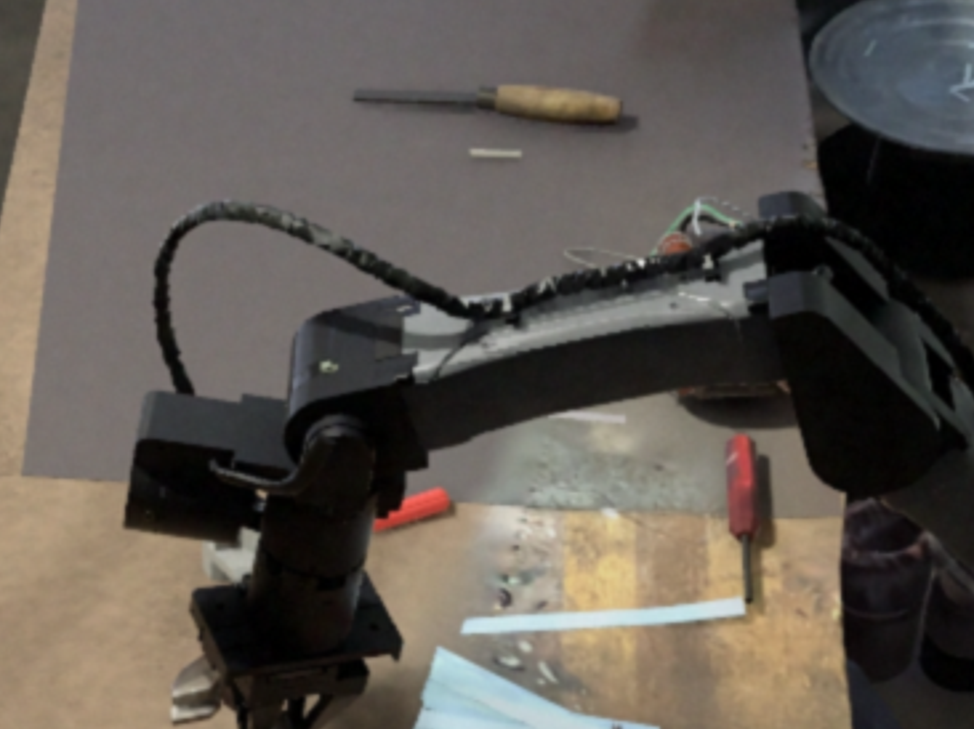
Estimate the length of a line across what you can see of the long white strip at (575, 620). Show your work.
Physical size ≈ 17.0 cm
Opposite edges: (463, 629), (744, 607)
Size in the image = √((744 - 463)² + (629 - 607)²) = 282 px
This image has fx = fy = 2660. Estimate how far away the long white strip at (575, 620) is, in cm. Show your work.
Depth = focal length × physical size / size in the image = 2660 × 17.0 / 282 = 160.4 cm
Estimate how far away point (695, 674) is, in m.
1.573
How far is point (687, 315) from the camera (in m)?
1.232
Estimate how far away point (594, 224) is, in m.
1.886
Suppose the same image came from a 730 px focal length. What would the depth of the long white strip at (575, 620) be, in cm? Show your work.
Depth = focal length × physical size / size in the image = 730 × 17.0 / 282 = 44.0 cm
